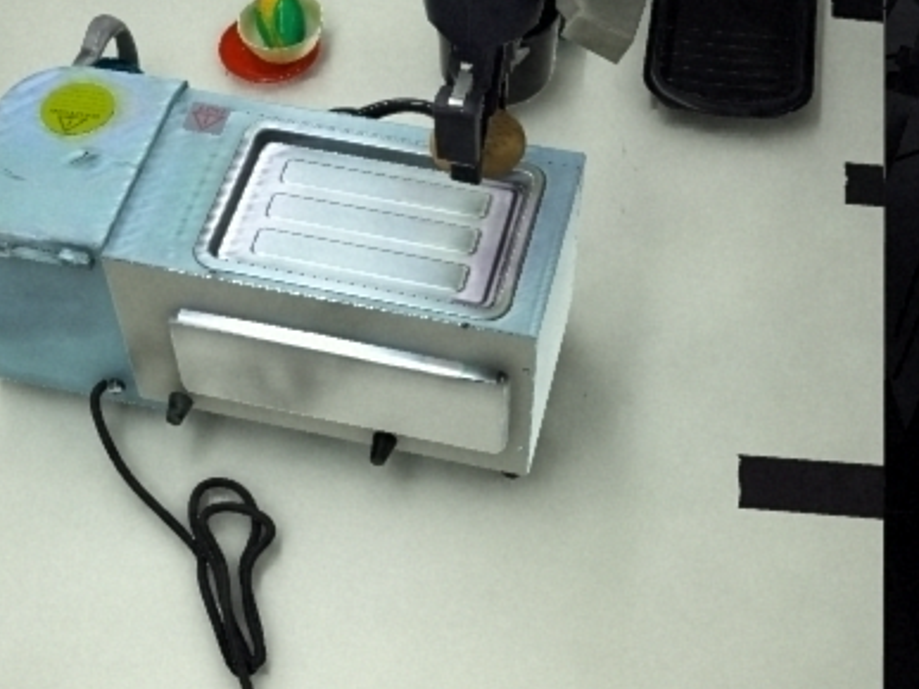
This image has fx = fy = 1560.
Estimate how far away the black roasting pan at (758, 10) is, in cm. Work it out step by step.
True size ~ 15.4 cm
Edges: (651, 18), (816, 25)
Size in pixels = sqrt((816 - 651)**2 + (25 - 18)**2) = 165 px
Depth = focal length * true size / size in pixels = 1560 * 15.4 / 165 = 145.6 cm
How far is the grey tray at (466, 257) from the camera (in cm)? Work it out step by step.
True size ~ 22.8 cm
Edges: (221, 187), (529, 246)
Size in pixels = sqrt((529 - 221)**2 + (246 - 187)**2) = 314 px
Depth = focal length * true size / size in pixels = 1560 * 22.8 / 314 = 113.3 cm
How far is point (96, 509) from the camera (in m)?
1.229
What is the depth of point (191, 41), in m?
1.514
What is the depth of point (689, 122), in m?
1.437
